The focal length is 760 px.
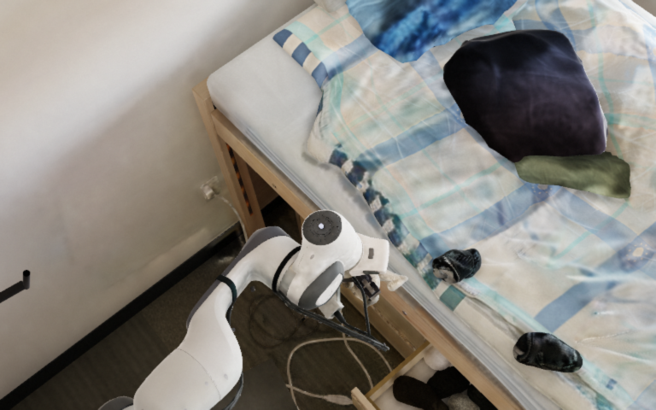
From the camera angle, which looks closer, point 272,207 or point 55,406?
point 55,406

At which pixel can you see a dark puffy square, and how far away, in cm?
(506,106), 182.2 cm

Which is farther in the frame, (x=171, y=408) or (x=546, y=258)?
(x=546, y=258)

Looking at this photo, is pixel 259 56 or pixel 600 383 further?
pixel 259 56

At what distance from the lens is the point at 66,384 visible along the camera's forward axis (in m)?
2.76

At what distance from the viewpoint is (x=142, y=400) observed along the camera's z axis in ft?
3.81

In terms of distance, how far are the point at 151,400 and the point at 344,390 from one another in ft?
5.27

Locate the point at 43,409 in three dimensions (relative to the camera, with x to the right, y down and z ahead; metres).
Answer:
(-1.019, 0.732, 2.720)

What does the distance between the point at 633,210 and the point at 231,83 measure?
104.8 centimetres

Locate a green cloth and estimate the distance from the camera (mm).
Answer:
[590,178], 1746 mm

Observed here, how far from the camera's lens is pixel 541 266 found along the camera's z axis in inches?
66.60

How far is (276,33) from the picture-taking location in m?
2.06

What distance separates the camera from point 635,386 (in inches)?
60.48

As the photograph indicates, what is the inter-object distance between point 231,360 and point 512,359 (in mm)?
678

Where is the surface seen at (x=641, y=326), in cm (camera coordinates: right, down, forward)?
(65.5, 25.5, 159.2)

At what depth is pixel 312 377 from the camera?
2.72m

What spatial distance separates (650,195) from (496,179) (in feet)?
1.14

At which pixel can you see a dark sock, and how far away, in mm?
(535, 351), 1536 mm

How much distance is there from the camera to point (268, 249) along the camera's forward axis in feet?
4.45

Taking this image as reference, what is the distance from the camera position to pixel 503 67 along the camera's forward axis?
1852 mm
